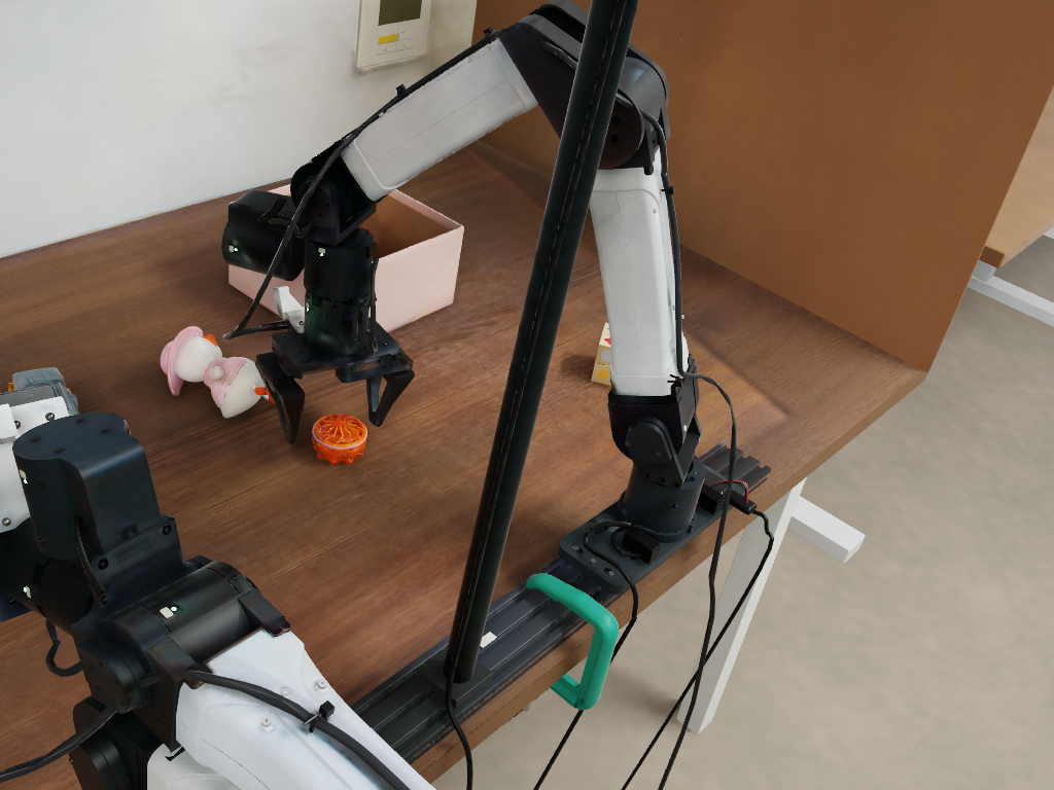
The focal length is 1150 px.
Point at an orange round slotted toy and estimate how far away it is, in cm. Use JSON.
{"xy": [335, 429], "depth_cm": 109.1}
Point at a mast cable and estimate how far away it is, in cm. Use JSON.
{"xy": [536, 320], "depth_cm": 67.3}
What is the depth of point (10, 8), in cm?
116.1
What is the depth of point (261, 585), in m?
0.953
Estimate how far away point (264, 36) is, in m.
1.418
